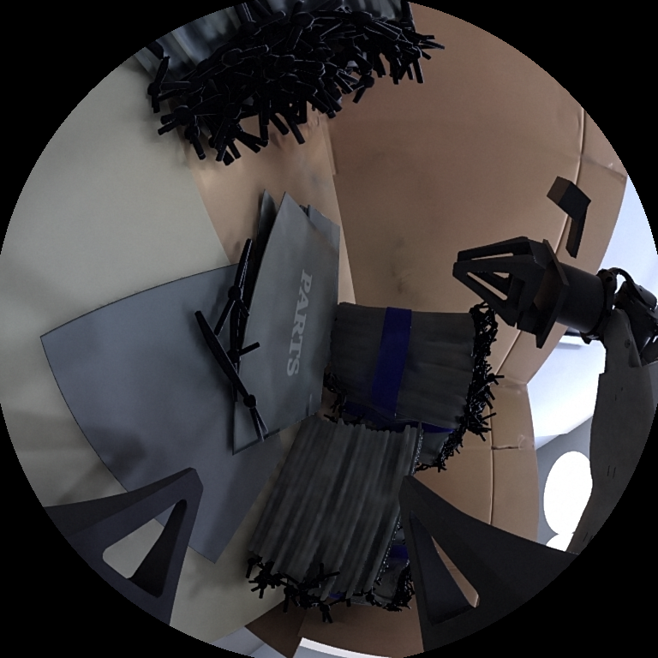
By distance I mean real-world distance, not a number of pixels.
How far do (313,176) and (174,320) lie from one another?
239mm

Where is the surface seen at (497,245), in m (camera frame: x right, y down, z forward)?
(0.161, -0.080, 0.171)

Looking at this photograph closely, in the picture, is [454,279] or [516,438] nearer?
[454,279]

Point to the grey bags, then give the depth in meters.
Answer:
[248, 81], 0.053 meters

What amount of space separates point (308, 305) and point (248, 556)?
25.9 cm

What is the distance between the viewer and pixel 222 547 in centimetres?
10.8

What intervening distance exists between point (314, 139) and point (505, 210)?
326 millimetres

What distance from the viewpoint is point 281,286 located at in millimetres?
166

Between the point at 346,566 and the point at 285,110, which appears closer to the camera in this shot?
the point at 285,110

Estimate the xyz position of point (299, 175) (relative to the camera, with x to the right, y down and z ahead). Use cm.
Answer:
(-3.2, -16.4, 20.9)

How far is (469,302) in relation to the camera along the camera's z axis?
43.9cm

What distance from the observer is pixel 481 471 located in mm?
479

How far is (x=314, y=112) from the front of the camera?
0.727 feet

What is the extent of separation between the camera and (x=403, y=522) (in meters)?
0.065

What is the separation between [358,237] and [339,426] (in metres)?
0.302

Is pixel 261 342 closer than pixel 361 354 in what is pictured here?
Yes

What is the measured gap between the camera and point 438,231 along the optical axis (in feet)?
1.121

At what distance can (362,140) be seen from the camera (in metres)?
0.255
